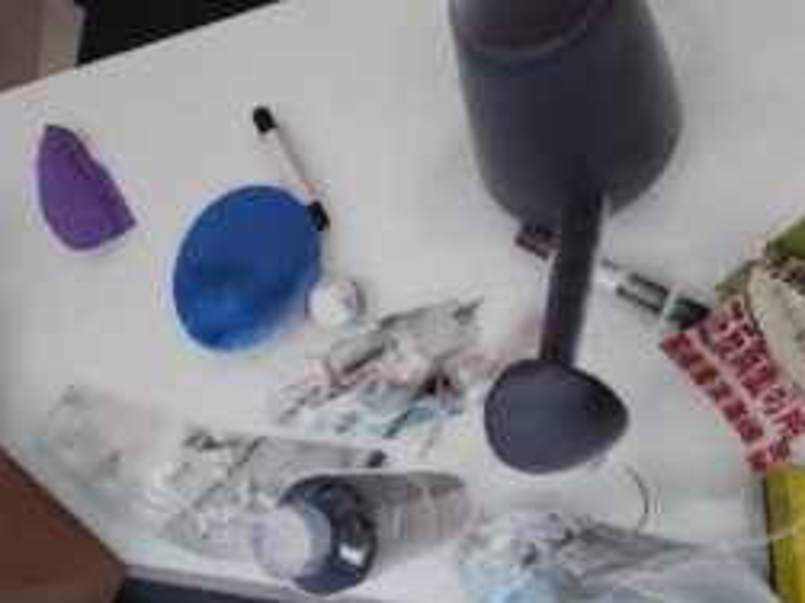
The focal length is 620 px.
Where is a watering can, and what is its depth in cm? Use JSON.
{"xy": [562, 158], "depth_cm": 37.6}
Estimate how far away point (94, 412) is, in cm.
62.7
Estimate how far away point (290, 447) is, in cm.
53.3
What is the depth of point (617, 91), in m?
0.341
